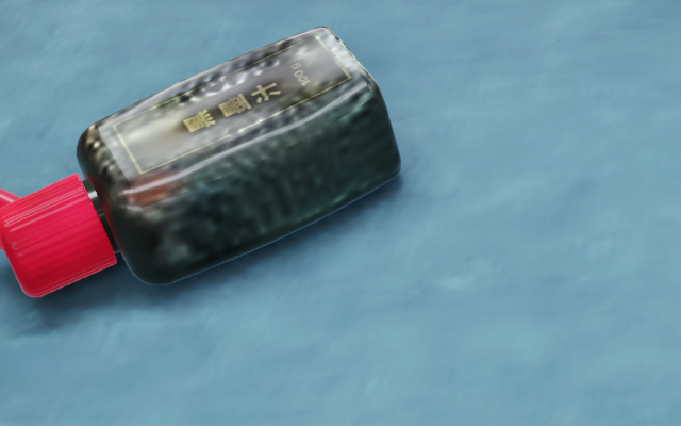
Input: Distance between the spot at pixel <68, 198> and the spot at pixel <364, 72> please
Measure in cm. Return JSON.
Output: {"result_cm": 8.3}
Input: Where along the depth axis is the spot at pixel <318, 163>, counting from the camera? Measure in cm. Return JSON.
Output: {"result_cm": 49.4}
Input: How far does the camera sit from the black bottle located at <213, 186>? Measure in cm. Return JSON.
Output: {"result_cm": 48.7}
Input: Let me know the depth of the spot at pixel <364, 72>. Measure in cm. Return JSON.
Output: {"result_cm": 50.1}
